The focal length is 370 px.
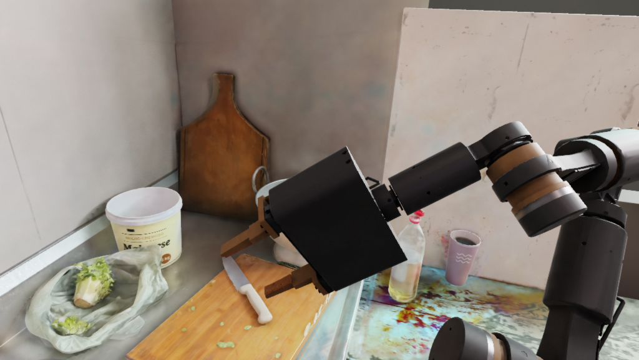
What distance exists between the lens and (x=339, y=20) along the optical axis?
1.040 meters

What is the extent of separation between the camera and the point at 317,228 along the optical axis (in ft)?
1.147

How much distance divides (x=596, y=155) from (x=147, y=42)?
1.097 meters

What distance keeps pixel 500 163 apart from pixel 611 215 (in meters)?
0.263

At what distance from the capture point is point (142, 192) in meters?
1.066

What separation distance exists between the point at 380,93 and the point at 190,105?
633 mm

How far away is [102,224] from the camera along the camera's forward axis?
3.229 feet

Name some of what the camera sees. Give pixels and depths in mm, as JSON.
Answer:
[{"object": "brown wooden paddle board", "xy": [211, 187], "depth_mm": 1250}, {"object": "kitchen knife", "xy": [238, 275], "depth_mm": 952}, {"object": "pinkish purple cup", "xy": [460, 242], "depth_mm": 1114}, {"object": "lettuce stump", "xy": [97, 282], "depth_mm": 865}, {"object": "pale green plastic bag", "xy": [133, 280], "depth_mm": 944}]

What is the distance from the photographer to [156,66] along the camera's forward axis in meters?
1.114

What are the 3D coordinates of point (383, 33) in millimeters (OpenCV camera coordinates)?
(175, -401, 1023)

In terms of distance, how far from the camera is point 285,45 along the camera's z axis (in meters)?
1.101

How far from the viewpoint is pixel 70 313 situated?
818 millimetres

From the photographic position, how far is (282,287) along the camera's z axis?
1.358 ft

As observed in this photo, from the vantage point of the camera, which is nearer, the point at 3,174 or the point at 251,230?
the point at 251,230

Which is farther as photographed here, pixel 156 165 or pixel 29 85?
pixel 156 165

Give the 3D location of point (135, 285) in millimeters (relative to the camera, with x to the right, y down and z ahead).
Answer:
(-462, 264, 935)

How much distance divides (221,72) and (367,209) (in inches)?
38.63

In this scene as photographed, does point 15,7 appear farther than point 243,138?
No
